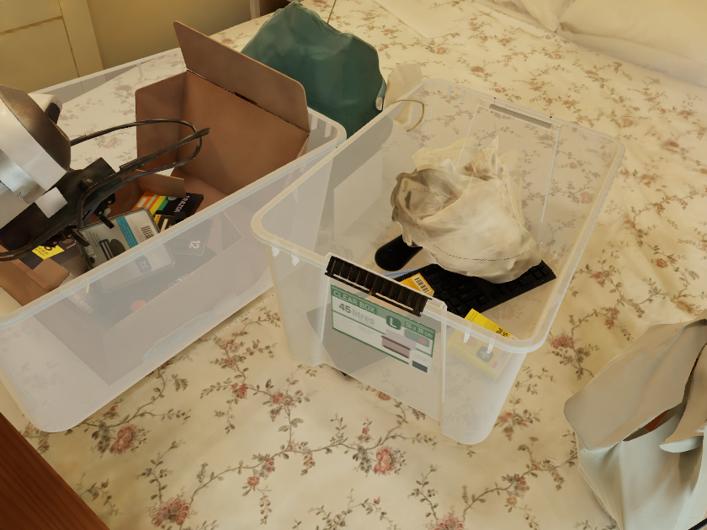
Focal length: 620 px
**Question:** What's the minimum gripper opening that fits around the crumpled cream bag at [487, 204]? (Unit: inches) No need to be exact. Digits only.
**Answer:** 9

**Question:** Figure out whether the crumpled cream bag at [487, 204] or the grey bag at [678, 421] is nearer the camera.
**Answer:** grey bag

